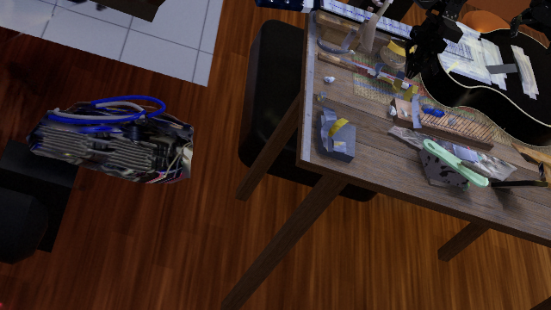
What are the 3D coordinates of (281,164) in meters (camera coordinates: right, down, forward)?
(0.023, 0.033, 2.502)

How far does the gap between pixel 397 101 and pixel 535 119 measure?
1.305 feet

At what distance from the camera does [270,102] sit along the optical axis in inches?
100.29

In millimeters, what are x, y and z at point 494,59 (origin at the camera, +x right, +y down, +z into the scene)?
(626, -272, 1968)

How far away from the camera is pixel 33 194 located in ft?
6.264

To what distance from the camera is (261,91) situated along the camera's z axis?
256.1 centimetres

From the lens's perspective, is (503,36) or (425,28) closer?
(425,28)

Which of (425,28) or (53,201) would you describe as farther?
(53,201)

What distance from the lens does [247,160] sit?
8.244 feet

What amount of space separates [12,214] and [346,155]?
3.088ft

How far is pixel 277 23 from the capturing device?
282.9cm

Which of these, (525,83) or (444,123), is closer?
(444,123)

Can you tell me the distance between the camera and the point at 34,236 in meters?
1.930

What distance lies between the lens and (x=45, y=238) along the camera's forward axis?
208.8cm

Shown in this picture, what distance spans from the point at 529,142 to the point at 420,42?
0.495m

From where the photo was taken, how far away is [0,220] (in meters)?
1.874

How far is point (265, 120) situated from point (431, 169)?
0.914 meters

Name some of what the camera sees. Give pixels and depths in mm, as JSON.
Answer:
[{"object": "mint green brush", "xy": [481, 182], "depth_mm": 1658}, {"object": "blue-grey block", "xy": [349, 130], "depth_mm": 1657}, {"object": "wooden fret wire holder board", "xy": [463, 131], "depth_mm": 1822}]
